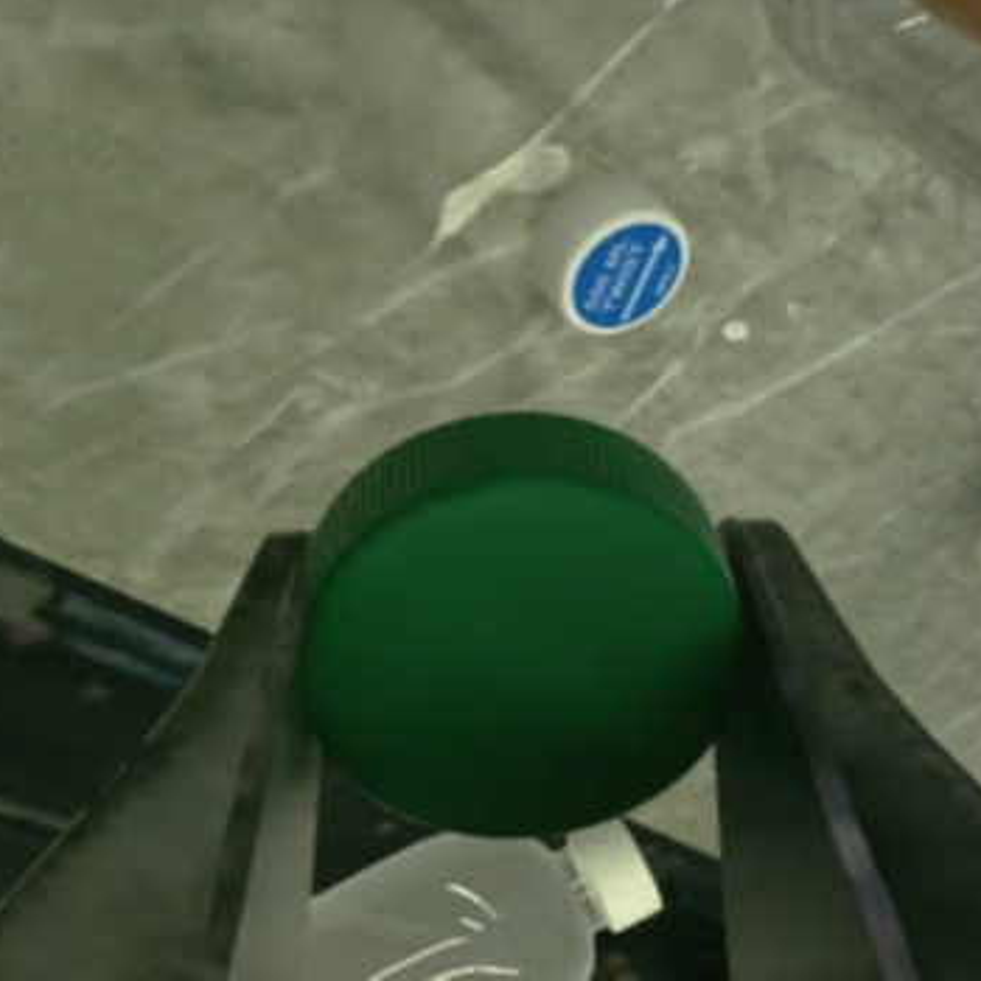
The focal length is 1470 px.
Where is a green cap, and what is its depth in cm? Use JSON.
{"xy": [503, 651], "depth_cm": 12.6}
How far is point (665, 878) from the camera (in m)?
0.515
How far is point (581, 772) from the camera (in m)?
0.133
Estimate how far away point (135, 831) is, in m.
0.103
